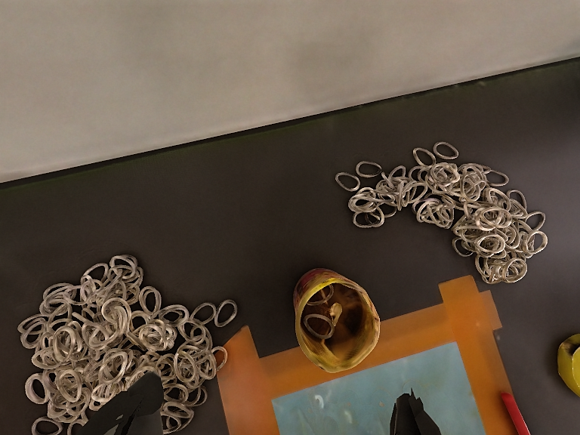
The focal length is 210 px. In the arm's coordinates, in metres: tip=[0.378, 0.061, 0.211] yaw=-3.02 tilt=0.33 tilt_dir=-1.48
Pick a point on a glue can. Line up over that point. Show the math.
Glue can: pixel (352, 340)
Where the gripper would land: (284, 308)
Error right in the image ≈ 0.063 m
Error up in the image ≈ -0.014 m
Image right, in the arm's axes = (cos(yaw), sin(yaw)) = (cos(-3.02), sin(-3.02)) = (-0.993, -0.121)
Image up, in the arm's axes = (-sin(yaw), cos(yaw)) = (0.121, -0.993)
Move = error right · image right + error up · image up = 0.063 · (-0.993, -0.121) + (-0.014) · (0.121, -0.993) = (-0.064, 0.006) m
New position = tip + move = (0.378, 0.061) + (-0.064, 0.006) = (0.314, 0.067) m
Length of the move = √((-0.064)² + 0.006²) = 0.064 m
Lined up to begin with (within 0.02 m)? 0.064 ≥ 0.02, so no
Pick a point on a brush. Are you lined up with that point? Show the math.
Brush: pixel (516, 418)
Where the gripper would land: (284, 308)
Error right in the image ≈ 0.239 m
Error up in the image ≈ -0.106 m
Image right, in the arm's axes = (cos(yaw), sin(yaw)) = (cos(-3.02), sin(-3.02)) = (-0.993, -0.121)
Image up, in the arm's axes = (-sin(yaw), cos(yaw)) = (0.121, -0.993)
Move = error right · image right + error up · image up = 0.239 · (-0.993, -0.121) + (-0.106) · (0.121, -0.993) = (-0.250, 0.076) m
New position = tip + move = (0.378, 0.061) + (-0.250, 0.076) = (0.128, 0.137) m
Length of the move = √((-0.250)² + 0.076²) = 0.261 m
Lined up (within 0.02 m)? 0.261 ≥ 0.02, so no
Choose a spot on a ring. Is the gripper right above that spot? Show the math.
Ring: pixel (504, 277)
Where the gripper would land: (284, 308)
Error right in the image ≈ 0.225 m
Error up in the image ≈ 0.038 m
Image right, in the arm's axes = (cos(yaw), sin(yaw)) = (cos(-3.02), sin(-3.02)) = (-0.993, -0.121)
Image up, in the arm's axes = (-sin(yaw), cos(yaw)) = (0.121, -0.993)
Move = error right · image right + error up · image up = 0.225 · (-0.993, -0.121) + 0.038 · (0.121, -0.993) = (-0.219, -0.065) m
New position = tip + move = (0.378, 0.061) + (-0.219, -0.065) = (0.159, -0.004) m
Length of the move = √((-0.219)² + (-0.065)²) = 0.228 m
Lined up (within 0.02 m)? 0.228 ≥ 0.02, so no
